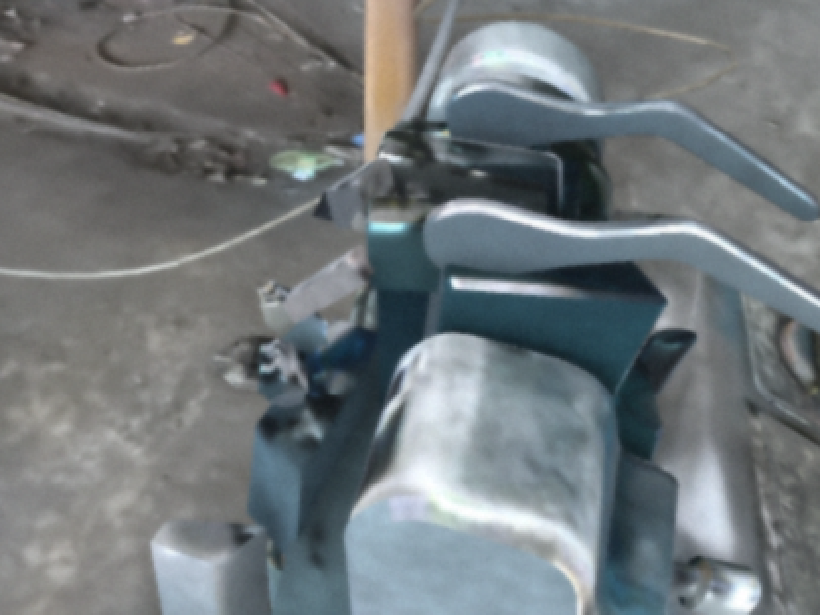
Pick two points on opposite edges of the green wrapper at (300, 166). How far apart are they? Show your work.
Real size ≈ 14.7 cm
Edges: (270, 166), (343, 166)
Size in the image = 343 - 270 = 73 px
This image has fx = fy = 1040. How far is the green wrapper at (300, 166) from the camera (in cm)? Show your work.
Distance from the camera = focal length * real size / size in the image = 1040 * 14.7 / 73 = 209.4 cm
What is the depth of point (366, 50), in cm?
191.6
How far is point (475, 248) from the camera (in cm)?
31.7
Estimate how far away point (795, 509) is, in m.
0.432
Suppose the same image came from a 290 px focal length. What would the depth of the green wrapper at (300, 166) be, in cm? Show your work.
Distance from the camera = focal length * real size / size in the image = 290 * 14.7 / 73 = 58.4 cm
